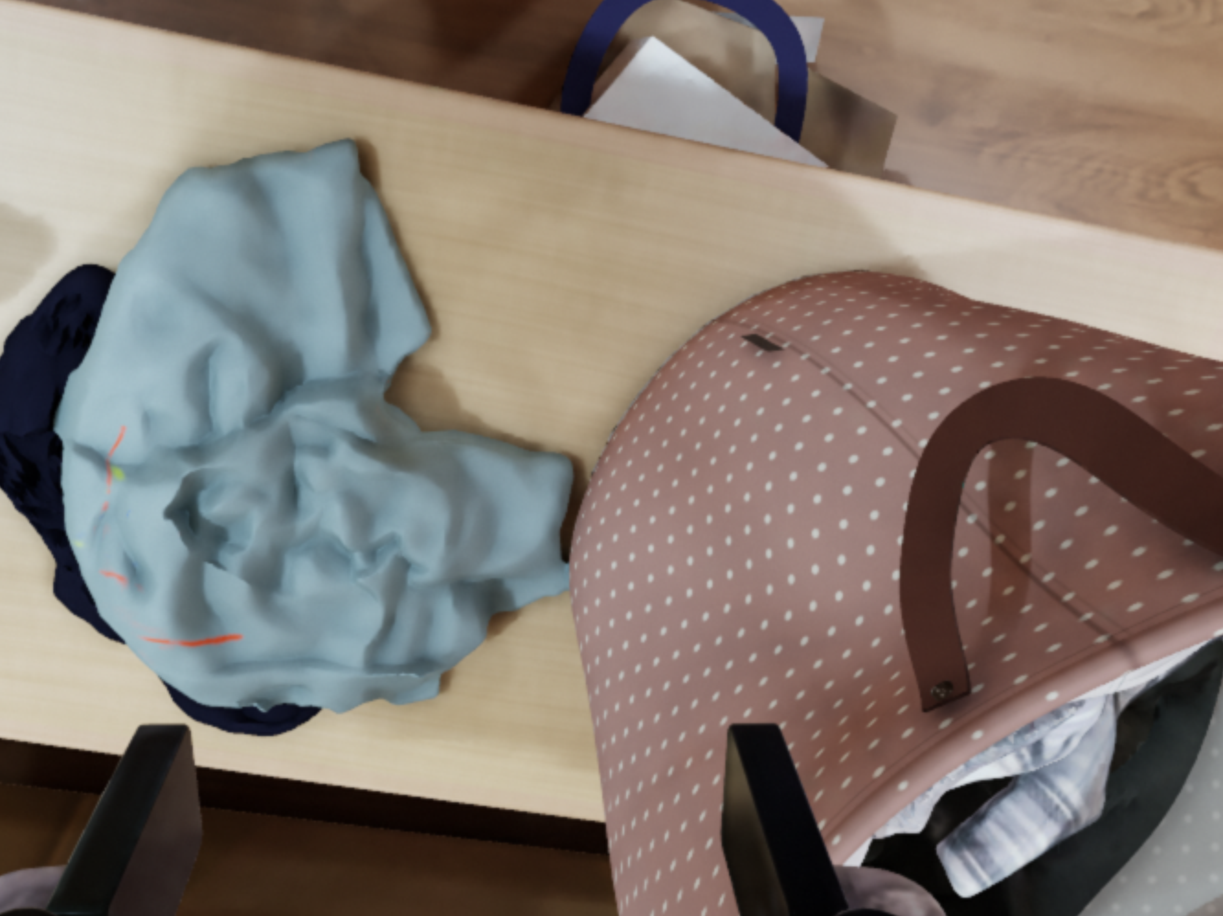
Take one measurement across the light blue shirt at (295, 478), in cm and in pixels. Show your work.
Physical size ≈ 35.5 cm
Edge pixels: (137, 244), (438, 691)
Size in pixels = √((438 − 137)² + (691 − 244)²) = 539 px
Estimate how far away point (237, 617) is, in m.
0.655
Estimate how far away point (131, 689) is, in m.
0.775
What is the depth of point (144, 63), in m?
0.656
